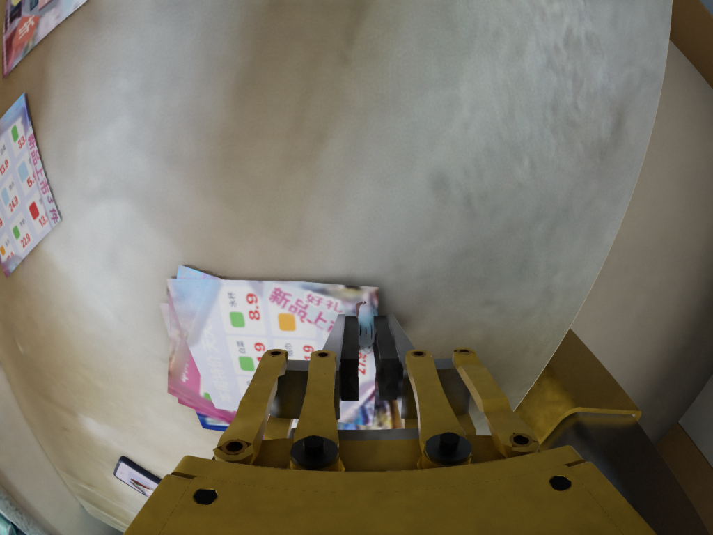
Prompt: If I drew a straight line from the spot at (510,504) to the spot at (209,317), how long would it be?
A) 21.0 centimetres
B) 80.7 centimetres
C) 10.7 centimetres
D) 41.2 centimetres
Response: A) 21.0 centimetres

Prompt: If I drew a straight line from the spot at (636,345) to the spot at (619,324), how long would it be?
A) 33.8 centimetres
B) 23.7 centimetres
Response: B) 23.7 centimetres

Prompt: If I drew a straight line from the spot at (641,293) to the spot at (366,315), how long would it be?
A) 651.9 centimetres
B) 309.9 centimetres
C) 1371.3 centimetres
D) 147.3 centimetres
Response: D) 147.3 centimetres

